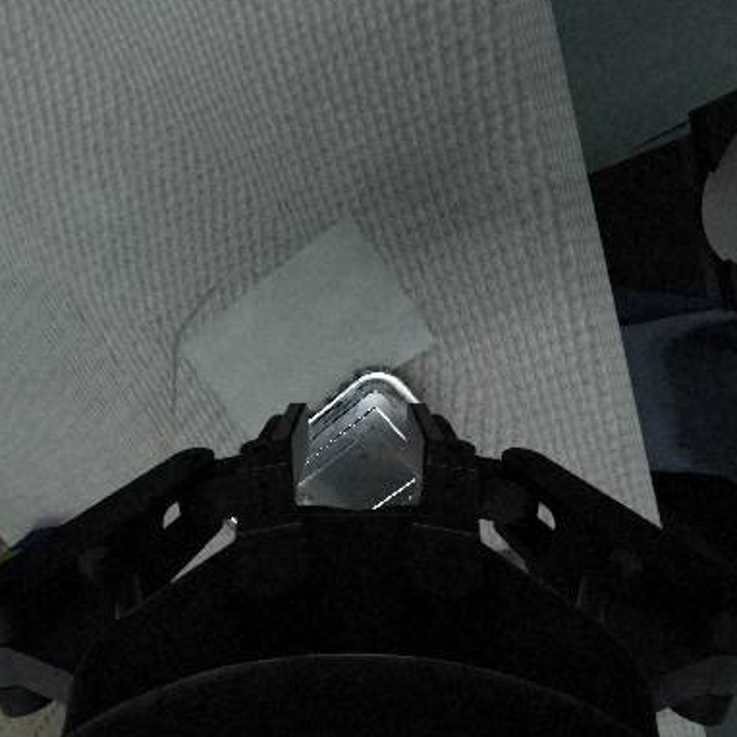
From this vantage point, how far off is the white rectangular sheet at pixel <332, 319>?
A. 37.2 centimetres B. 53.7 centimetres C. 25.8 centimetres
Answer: A
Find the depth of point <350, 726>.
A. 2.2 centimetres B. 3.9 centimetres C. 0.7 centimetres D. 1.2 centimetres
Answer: A
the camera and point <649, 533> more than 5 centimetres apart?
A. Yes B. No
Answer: A
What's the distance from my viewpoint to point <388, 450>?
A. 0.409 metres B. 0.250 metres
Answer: A
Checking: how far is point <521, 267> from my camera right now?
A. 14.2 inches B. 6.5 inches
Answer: A
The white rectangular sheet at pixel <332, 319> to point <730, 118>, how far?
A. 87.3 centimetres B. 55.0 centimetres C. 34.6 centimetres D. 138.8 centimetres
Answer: C
